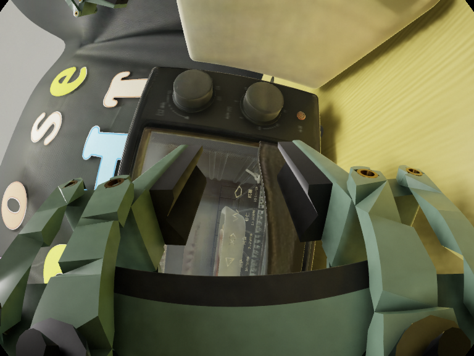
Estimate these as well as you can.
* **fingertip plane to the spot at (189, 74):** 7.8 cm
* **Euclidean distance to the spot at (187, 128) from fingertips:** 8.2 cm
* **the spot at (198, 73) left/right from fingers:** 3.7 cm left
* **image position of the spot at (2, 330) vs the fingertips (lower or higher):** Lower
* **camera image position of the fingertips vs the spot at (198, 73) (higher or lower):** Lower
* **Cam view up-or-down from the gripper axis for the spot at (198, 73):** Up
